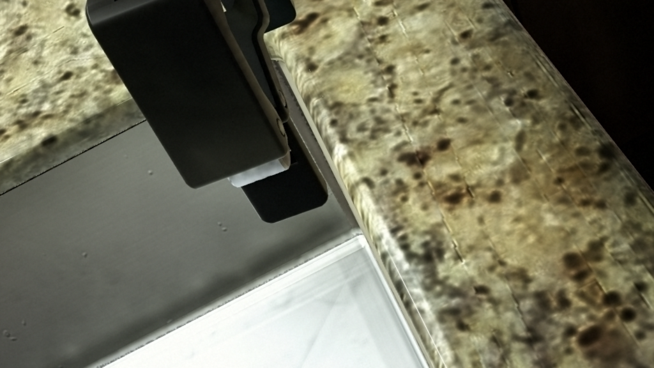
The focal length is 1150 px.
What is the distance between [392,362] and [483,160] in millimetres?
179

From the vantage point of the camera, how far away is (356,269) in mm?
613

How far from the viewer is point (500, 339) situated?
14.41 inches

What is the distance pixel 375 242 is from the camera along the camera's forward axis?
0.41 metres

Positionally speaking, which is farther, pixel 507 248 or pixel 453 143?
pixel 453 143

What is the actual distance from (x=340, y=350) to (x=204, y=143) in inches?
12.38

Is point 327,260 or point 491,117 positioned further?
point 327,260

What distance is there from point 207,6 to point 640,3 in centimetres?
69.5

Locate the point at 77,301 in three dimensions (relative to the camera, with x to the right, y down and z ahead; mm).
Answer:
(-128, 60, 593)

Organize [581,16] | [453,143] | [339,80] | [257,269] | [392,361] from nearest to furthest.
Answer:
[453,143]
[339,80]
[392,361]
[257,269]
[581,16]

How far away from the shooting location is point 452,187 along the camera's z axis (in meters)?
0.41

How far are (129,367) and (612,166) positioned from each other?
1.072 feet

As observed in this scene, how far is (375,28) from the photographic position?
19.19 inches

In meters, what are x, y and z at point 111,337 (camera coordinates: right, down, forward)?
(-0.116, 0.082, 0.617)

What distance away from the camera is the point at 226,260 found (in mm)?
606

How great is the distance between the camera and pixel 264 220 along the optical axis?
34.4 cm

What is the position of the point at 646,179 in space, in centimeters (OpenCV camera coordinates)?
(28.7, -0.4, 103.4)

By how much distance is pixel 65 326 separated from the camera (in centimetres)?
60.2

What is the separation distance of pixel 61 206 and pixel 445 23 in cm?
20.6

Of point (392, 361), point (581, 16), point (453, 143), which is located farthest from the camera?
point (581, 16)

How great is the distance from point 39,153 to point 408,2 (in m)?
0.18

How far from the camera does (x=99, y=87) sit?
53.1 cm

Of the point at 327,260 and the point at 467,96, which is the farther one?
the point at 327,260
